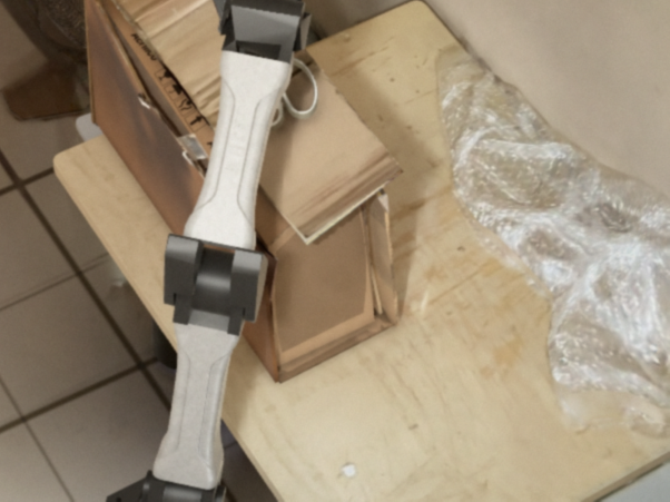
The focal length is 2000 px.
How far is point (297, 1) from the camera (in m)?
1.883
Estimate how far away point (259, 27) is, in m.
1.868
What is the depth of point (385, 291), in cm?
228.5
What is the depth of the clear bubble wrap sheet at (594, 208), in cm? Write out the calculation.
Real size ≈ 17.3 cm
Edges: (512, 251), (644, 183)
Size in the image = √((644 - 512)² + (251 - 183)²) = 148 px
Distance = focal length · real size / size in the image = 2000 · 17.3 / 148 = 233.8 cm
